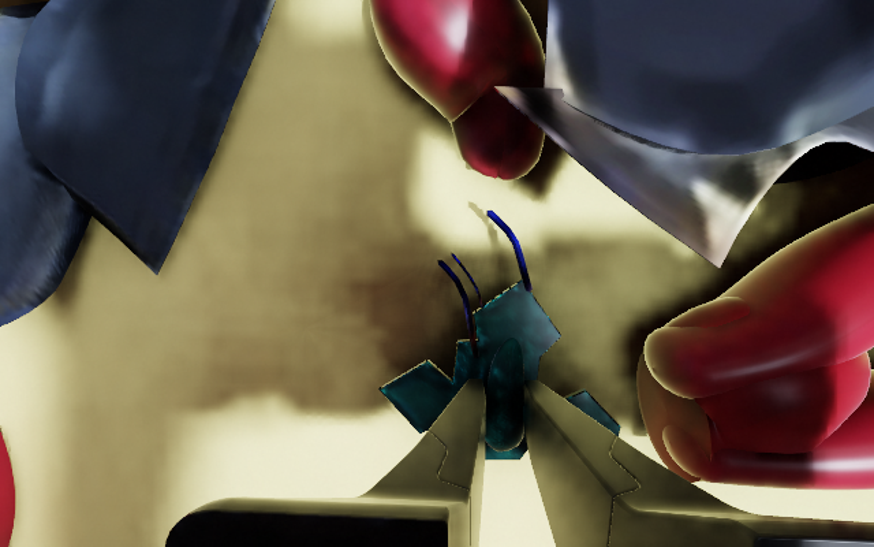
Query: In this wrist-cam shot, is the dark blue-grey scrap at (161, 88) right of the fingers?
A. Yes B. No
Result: B
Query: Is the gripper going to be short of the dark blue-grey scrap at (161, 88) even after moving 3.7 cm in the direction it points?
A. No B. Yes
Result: A
